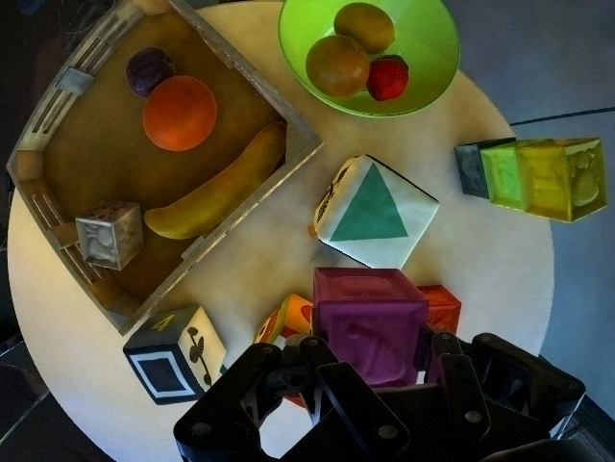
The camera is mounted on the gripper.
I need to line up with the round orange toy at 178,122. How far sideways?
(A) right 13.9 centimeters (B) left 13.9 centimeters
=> B
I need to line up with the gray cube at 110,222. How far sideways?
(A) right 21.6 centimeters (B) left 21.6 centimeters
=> B
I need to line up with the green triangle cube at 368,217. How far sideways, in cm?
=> Right 1.6 centimeters
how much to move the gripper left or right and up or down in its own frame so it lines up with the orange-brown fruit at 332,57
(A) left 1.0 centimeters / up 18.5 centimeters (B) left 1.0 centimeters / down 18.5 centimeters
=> A
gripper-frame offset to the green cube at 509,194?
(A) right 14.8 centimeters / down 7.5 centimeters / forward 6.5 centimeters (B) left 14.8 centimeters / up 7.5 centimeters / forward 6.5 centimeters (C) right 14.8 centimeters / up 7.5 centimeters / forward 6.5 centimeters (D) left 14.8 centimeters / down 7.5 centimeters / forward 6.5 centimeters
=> C
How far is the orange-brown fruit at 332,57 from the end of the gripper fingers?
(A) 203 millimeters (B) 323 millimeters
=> A
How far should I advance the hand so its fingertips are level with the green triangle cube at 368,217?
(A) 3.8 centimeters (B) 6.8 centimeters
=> B
